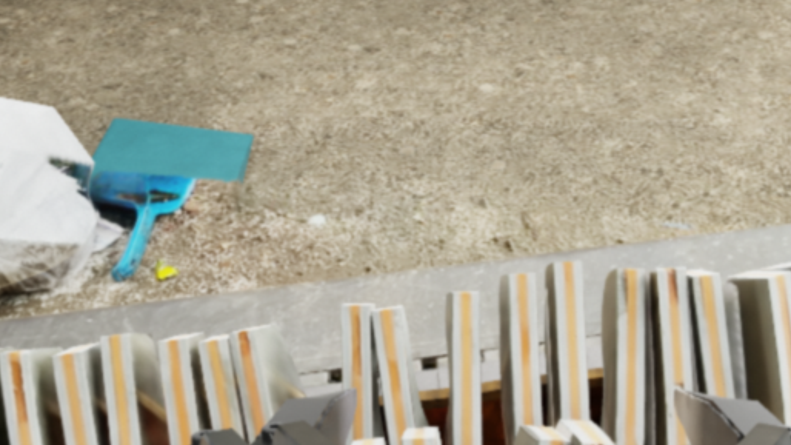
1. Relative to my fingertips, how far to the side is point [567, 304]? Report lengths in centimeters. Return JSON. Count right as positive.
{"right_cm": 2.6}
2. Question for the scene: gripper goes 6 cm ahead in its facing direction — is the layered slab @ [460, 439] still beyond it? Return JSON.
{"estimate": true}
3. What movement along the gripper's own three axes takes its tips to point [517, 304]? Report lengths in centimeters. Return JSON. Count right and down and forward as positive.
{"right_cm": 0.5, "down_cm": -0.6, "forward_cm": 10.5}
